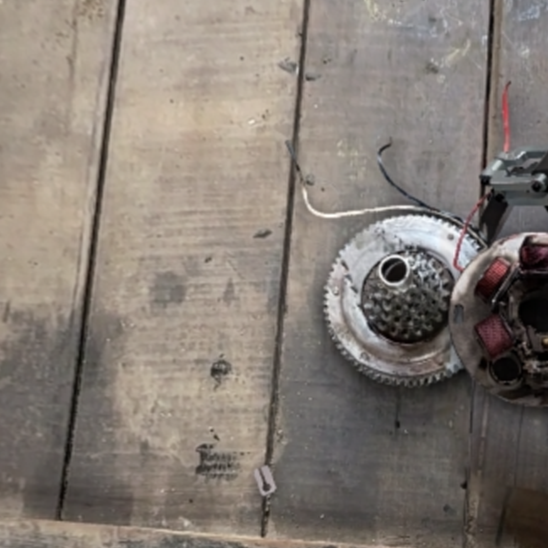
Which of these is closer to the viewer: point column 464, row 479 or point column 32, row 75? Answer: Point column 464, row 479.
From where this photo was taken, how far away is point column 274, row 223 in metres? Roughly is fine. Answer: 1.02 m.
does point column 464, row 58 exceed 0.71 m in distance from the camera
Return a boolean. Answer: True
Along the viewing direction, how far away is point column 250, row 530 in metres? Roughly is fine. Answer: 0.96 m.
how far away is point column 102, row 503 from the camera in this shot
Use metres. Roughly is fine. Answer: 0.99 m.
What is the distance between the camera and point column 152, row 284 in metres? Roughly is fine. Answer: 1.02 m.
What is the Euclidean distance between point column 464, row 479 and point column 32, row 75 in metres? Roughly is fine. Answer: 0.45 m.
